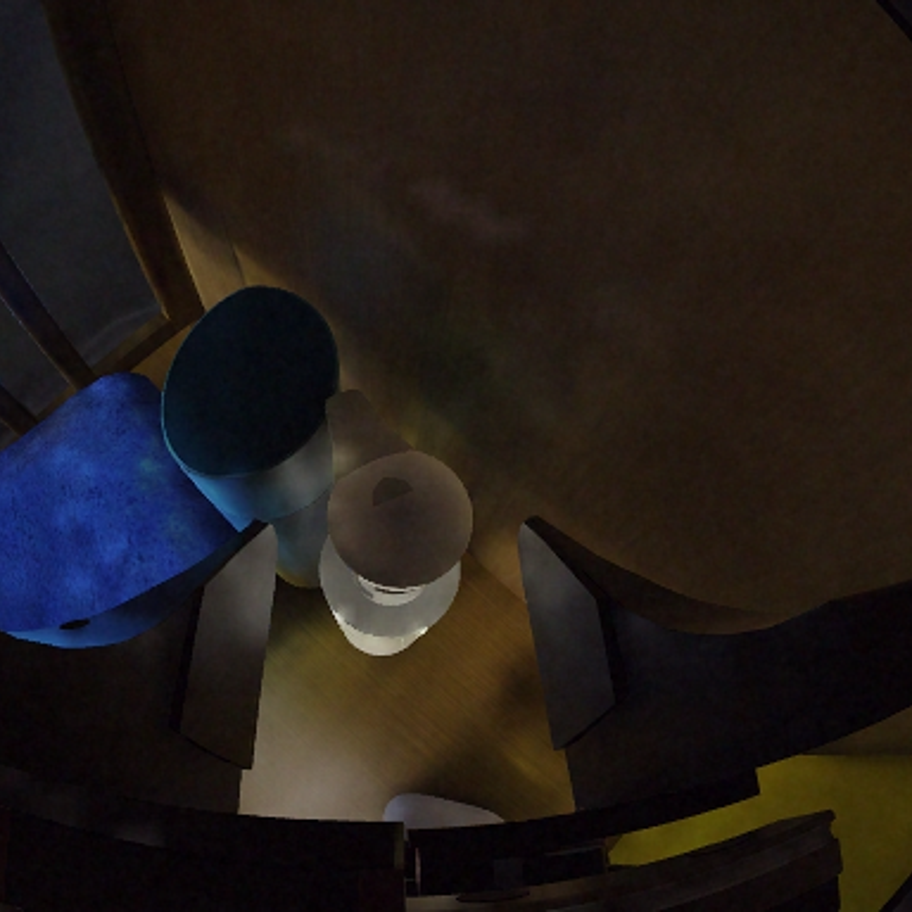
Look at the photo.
Is the pointing axis of your fingers within 14mm of the spot at pixel (459, 421)?
[A] Yes
[B] No
[B]
How far ahead along the tool axis is the spot at pixel (459, 421) from the TCP?
[A] 31mm
[B] 56mm
[B]
Can you tell me the distance from the gripper's fingers to the spot at pixel (464, 36)?
[A] 117mm
[B] 83mm
[A]
Find the depth of the spot at pixel (176, 305).
[A] 716mm
[B] 327mm
[C] 1569mm
[D] 3439mm
[B]
right shift needed to reach the spot at pixel (176, 305)?
[A] No
[B] Yes
[A]
